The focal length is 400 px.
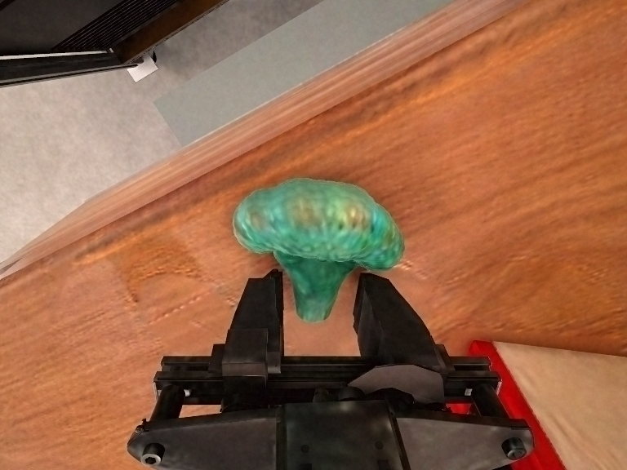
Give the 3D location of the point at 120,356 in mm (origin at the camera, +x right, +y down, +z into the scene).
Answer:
(-90, 57, 188)

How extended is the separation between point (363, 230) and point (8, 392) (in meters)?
0.198

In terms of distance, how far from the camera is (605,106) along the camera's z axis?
0.454 ft

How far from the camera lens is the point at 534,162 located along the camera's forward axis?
147 mm

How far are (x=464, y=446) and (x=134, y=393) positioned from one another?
6.36 inches

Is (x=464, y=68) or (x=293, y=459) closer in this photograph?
(x=293, y=459)

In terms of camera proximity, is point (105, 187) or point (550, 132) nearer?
point (550, 132)

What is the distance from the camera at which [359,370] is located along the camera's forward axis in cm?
11.9

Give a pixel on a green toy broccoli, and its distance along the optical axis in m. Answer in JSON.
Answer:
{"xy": [298, 212], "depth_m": 0.120}

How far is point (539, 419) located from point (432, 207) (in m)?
0.086

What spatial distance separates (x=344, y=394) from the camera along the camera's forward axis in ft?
0.333

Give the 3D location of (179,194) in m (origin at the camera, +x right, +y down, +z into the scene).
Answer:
(-0.051, -0.015, 0.154)

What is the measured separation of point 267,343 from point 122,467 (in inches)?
6.86

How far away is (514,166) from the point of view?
0.148 m

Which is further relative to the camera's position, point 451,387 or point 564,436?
point 564,436

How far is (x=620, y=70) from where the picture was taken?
133 mm

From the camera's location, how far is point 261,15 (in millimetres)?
709

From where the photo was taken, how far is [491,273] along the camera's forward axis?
0.168m
